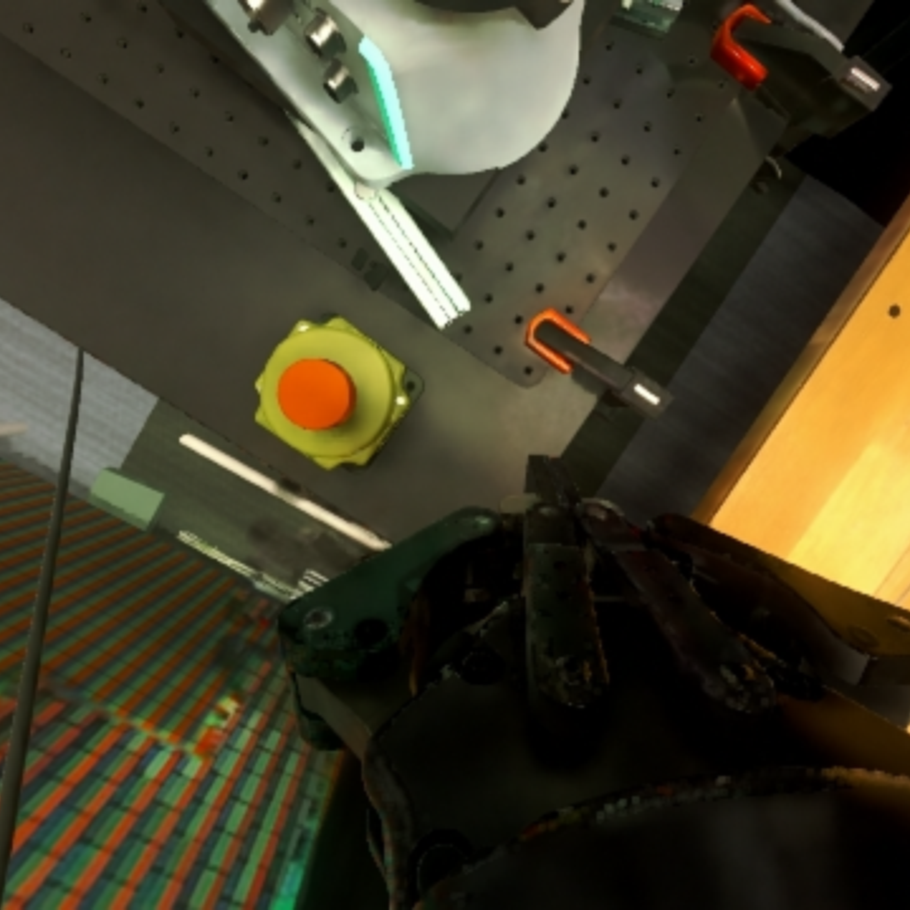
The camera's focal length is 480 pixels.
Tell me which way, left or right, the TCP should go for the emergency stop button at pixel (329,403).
Left

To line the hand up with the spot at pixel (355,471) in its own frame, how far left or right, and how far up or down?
105 millimeters left, 72 millimeters down

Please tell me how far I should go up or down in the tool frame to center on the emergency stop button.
1 millimeter up

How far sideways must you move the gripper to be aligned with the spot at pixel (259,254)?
168 millimeters left

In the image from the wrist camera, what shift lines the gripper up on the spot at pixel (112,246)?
267 millimeters left, 79 millimeters up

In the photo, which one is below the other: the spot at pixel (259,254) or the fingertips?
The fingertips

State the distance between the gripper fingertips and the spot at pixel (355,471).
208 millimeters

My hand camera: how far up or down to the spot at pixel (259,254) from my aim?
74 millimeters up

